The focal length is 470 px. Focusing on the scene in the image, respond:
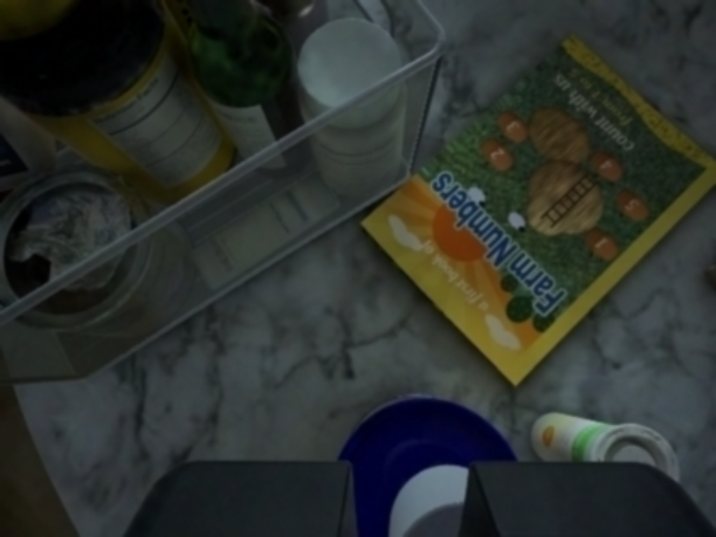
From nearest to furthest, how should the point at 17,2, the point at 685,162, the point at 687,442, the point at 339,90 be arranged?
the point at 17,2 < the point at 339,90 < the point at 687,442 < the point at 685,162

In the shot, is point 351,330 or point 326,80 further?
point 351,330

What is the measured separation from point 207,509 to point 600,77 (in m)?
0.34

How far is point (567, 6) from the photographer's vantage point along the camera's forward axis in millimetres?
330

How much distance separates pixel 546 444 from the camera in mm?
246

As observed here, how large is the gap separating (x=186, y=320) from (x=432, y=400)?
16.4 centimetres

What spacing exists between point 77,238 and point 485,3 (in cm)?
30.6

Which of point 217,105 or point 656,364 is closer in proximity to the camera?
point 217,105

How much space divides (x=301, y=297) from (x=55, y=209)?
143 millimetres

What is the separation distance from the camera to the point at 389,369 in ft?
0.93

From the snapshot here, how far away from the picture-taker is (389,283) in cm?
29.4

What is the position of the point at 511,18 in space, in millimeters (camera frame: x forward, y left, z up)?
(330, -107, 174)

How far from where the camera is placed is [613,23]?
326mm

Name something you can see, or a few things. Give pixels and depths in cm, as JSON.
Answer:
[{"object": "clear case", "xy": [178, 280], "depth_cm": 23.5}, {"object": "yellow book", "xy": [536, 262], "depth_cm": 28.4}]

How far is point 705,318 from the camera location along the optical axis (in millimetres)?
283

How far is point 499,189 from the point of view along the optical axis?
0.950 feet

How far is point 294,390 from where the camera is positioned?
282 millimetres

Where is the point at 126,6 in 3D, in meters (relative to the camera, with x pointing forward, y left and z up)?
(0.175, 0.086, 0.097)
